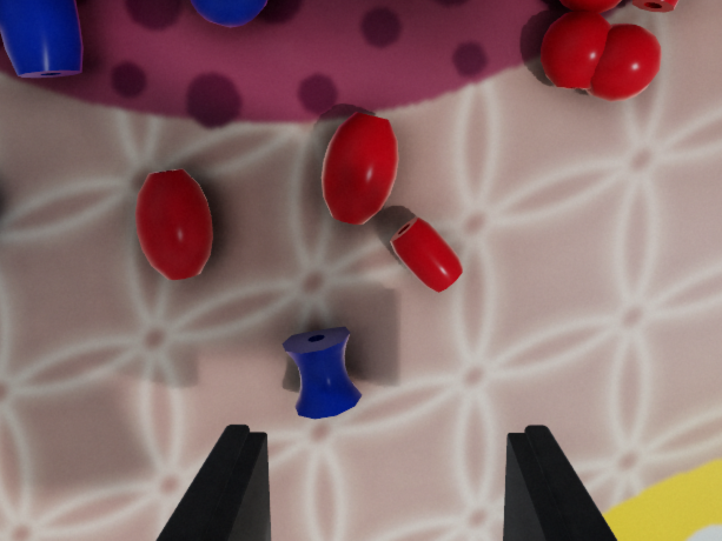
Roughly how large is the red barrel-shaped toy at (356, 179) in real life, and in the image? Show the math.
Physical span ≈ 2.3 cm
Endpoints: (346, 222), (373, 115)
Apparent span = sqrt((373 - 346)^2 + (222 - 115)^2) = 110 px
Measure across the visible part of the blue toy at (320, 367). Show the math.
Physical span ≈ 2.0 cm
Endpoints: (314, 330), (330, 416)
Apparent span = sqrt((330 - 314)^2 + (416 - 330)^2) = 87 px
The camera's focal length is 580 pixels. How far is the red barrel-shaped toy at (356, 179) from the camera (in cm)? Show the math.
Distance from the camera = focal length * physical span / apparent span = 580 * 2.3 / 110 = 12.1 cm
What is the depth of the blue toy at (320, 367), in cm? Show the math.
Distance from the camera = focal length * physical span / apparent span = 580 * 2.0 / 87 = 13.3 cm
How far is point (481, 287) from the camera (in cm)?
13.8
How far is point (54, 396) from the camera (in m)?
0.14
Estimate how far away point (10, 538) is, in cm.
14.6
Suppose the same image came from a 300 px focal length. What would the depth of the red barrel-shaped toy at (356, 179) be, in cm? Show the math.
Distance from the camera = focal length * physical span / apparent span = 300 * 2.3 / 110 = 6.3 cm
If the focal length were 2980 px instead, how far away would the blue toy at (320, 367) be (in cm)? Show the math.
Distance from the camera = focal length * physical span / apparent span = 2980 * 2.0 / 87 = 68.5 cm
